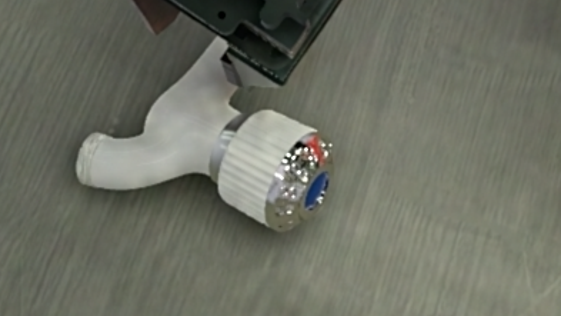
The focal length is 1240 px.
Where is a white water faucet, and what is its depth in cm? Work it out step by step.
Position in the image: (184, 136)
Edges: (151, 109), (282, 231)
Span in pixels = √((282 − 151)² + (231 − 109)²) = 179 px
Actual span ≈ 6.7 cm
Distance from the camera = focal length × actual span / span in pixels = 1240 × 6.7 / 179 = 46.4 cm
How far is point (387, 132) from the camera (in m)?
0.481
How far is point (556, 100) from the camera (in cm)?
49.0
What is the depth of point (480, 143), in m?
0.481
